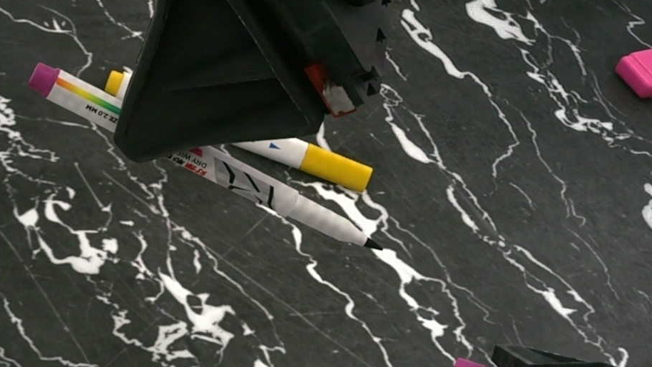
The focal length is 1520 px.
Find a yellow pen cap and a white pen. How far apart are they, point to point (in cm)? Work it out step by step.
Yellow pen cap: at (333, 168), depth ≈ 67.0 cm
White pen: at (197, 159), depth ≈ 51.8 cm
Offset in the image plane ≈ 6.0 cm
Depth offset = 67.0 - 51.8 = 15.2 cm
Distance = √(offset in the image plane² + depth offset²) = √(6.0² + 15.2²) = 16.3 cm
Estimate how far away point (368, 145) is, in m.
0.701
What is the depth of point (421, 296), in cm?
63.8
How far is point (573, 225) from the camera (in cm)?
70.0
